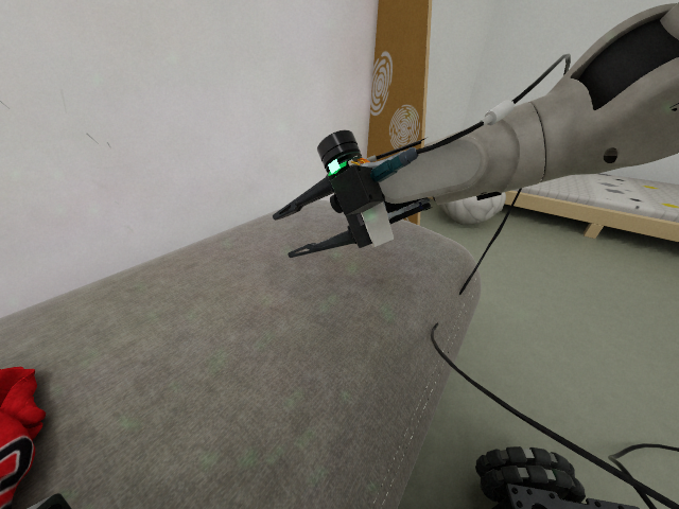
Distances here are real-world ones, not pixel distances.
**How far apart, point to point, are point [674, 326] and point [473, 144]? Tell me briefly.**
approx 49.3 in

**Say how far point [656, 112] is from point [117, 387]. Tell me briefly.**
approx 18.0 in

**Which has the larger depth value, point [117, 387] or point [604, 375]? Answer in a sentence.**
That would be point [604, 375].

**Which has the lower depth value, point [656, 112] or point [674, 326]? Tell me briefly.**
Looks like point [656, 112].

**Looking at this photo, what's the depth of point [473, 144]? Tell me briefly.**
About 8.3 in.

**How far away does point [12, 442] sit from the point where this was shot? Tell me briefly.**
Roughly 6.5 in.

